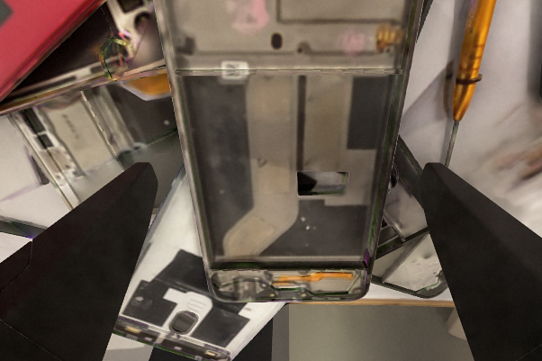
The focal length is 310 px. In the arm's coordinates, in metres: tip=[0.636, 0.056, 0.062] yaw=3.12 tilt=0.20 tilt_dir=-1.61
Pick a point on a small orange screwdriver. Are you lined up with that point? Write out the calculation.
Small orange screwdriver: at (473, 43)
Spot straight below the gripper: (288, 148)
Error right in the picture ≈ 0.070 m
Error up in the picture ≈ 0.034 m
Picture right, in the arm's axes = (cos(yaw), sin(yaw)) = (cos(3.12), sin(3.12)) = (-1.000, 0.022)
Picture up, in the arm's axes = (-sin(yaw), cos(yaw)) = (-0.022, -1.000)
Move = error right · picture right + error up · picture up = 0.070 · (-1.000, 0.022) + 0.034 · (-0.022, -1.000) = (-0.071, -0.032) m
New position = tip + move = (0.636, 0.056) + (-0.071, -0.032) = (0.565, 0.024) m
Distance to move = √((-0.071)² + (-0.032)²) = 0.078 m
Lined up (within 0.02 m)? 0.078 ≥ 0.02, so no
